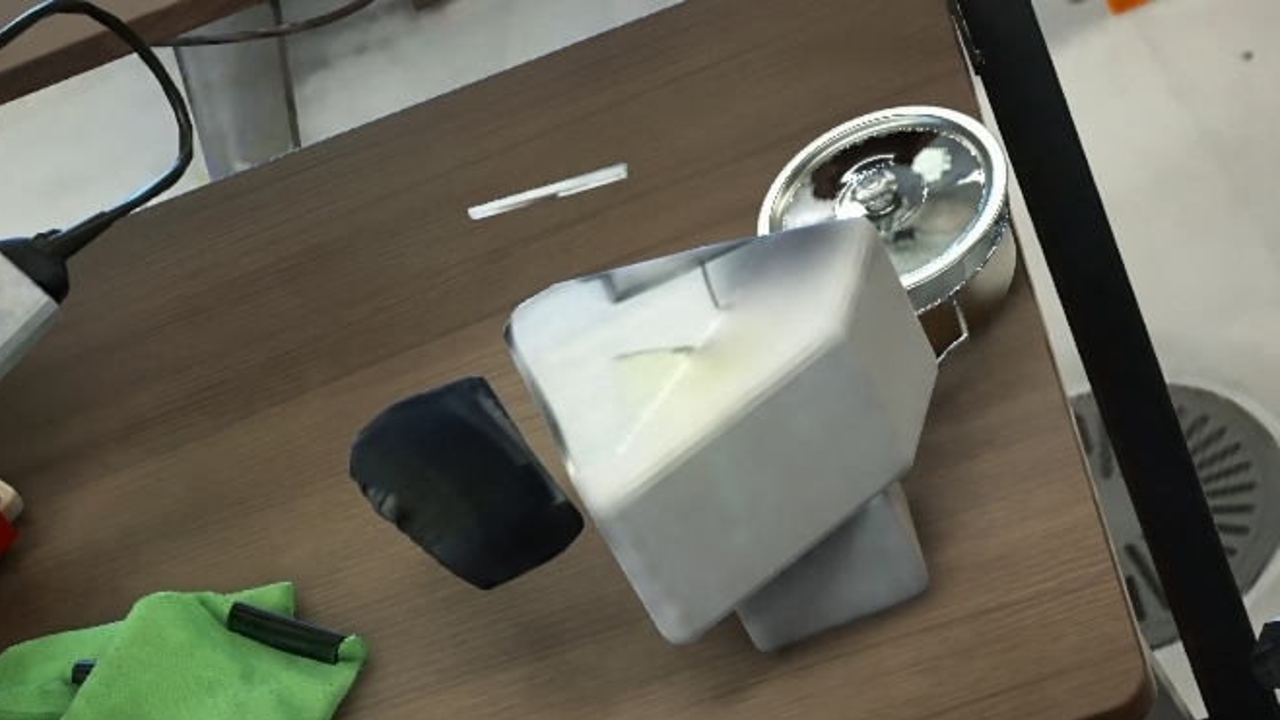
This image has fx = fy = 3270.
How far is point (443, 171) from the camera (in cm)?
140.5
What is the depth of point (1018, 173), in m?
1.389
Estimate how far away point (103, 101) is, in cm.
279.9
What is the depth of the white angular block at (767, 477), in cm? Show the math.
Actual size ≈ 14.4 cm
Endpoints: (684, 252), (825, 632)
Size in pixels = √((825 - 684)² + (632 - 252)²) = 405 px
Distance from the camera = focal length · actual size / size in pixels = 3270 · 14.4 / 405 = 116.3 cm
